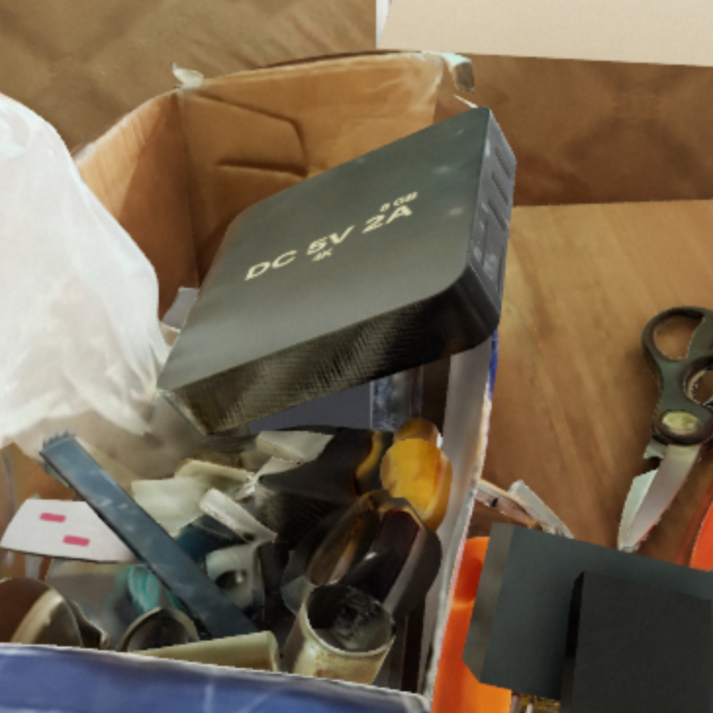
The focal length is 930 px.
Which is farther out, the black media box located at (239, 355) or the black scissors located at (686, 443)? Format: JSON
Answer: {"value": "black scissors"}
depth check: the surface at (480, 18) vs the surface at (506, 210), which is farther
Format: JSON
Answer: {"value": "surface at (480, 18)"}
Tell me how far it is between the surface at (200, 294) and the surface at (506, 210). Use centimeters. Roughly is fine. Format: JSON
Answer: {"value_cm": 12}
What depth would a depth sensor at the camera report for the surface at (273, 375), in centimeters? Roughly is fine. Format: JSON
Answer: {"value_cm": 29}
